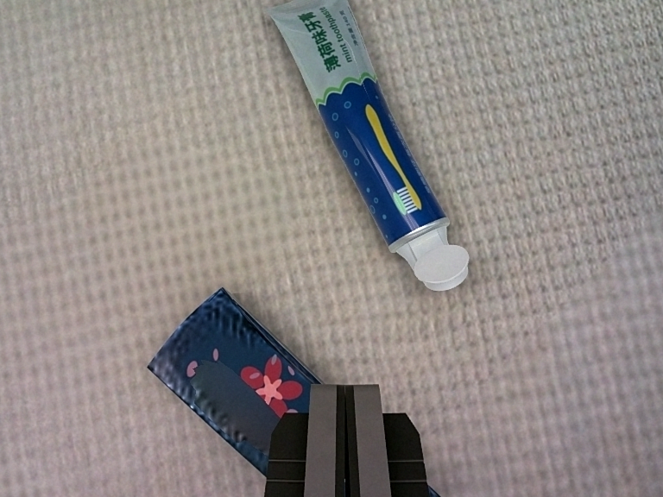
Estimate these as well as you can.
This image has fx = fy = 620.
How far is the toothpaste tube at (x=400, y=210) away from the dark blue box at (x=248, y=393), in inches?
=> 5.1
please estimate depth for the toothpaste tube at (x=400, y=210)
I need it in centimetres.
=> 34.3
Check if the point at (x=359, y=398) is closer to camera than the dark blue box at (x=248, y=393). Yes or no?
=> Yes
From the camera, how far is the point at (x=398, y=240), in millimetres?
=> 346
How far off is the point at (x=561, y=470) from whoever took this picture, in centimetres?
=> 36.1
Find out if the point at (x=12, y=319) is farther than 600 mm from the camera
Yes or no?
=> No
